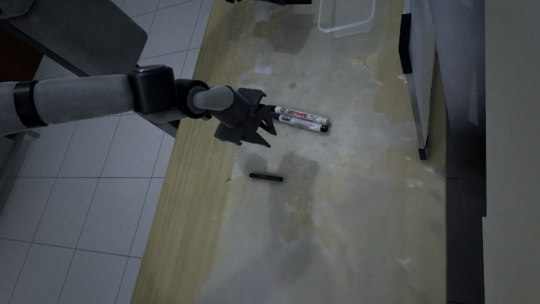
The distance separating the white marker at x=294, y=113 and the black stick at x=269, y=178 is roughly 142mm.
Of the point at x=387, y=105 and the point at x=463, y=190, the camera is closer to the point at x=387, y=105.
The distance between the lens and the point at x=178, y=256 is 797mm.
